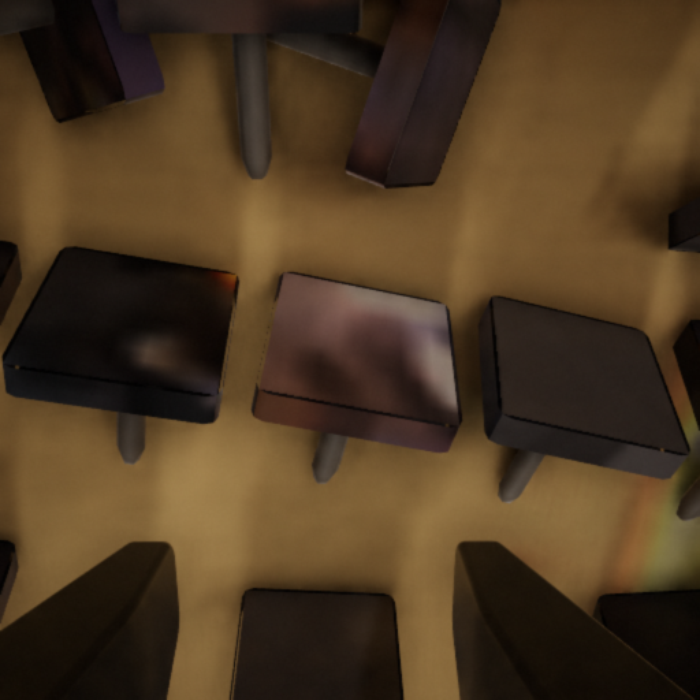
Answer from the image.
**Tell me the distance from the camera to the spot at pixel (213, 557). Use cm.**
It's about 9.6 cm away.

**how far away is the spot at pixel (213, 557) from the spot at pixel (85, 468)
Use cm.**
Close to 1.8 cm.

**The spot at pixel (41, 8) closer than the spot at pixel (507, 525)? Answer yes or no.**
yes

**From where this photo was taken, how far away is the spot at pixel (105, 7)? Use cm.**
It's 6.2 cm away.

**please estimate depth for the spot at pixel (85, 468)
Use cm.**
Approximately 9.1 cm.

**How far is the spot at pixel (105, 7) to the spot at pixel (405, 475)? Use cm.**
Around 5.6 cm.

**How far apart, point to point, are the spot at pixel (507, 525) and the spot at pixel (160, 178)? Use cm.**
approx 5.4 cm

